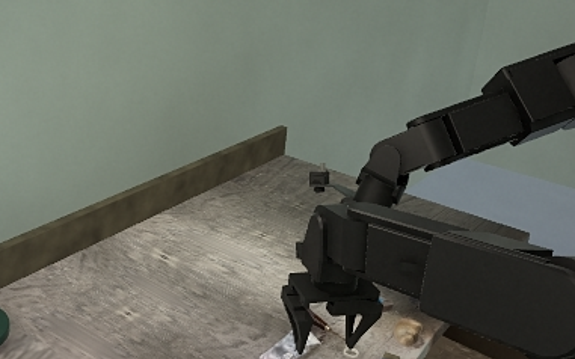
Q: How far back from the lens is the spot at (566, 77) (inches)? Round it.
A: Roughly 48 inches
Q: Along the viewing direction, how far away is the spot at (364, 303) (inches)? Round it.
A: Roughly 40 inches
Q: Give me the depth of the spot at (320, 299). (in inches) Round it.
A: Roughly 38 inches
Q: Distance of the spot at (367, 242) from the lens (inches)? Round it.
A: Roughly 35 inches
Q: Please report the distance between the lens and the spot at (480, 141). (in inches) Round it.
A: Roughly 46 inches
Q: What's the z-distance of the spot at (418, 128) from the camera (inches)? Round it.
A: Roughly 45 inches
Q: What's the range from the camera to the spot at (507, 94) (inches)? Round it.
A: Roughly 47 inches
